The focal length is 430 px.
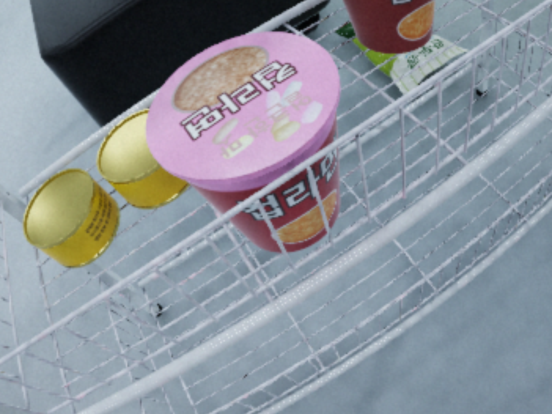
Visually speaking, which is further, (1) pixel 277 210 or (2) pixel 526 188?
(2) pixel 526 188

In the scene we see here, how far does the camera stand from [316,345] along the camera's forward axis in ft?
1.829

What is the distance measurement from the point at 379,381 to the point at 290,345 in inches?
5.27

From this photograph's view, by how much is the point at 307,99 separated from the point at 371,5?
0.168 metres

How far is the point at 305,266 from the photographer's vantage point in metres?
0.627

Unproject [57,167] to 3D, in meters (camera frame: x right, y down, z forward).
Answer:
(-0.218, -0.041, 0.388)

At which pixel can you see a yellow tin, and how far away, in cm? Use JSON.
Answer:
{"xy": [57, 221], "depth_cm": 30.1}

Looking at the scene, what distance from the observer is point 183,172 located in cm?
19.2

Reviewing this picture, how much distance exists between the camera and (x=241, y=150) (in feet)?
0.616

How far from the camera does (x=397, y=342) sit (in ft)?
1.739

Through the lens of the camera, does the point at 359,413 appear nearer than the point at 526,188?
Yes

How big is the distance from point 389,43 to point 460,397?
413 mm

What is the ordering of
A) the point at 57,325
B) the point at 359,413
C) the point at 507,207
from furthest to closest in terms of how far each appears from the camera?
the point at 507,207 → the point at 359,413 → the point at 57,325

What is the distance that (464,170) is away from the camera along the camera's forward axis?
267 millimetres

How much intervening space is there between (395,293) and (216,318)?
392 mm

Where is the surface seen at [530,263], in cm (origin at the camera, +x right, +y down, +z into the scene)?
(36.2, 7.5, 52.9)

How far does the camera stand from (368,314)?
56.2 centimetres

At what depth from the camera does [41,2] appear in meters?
0.813
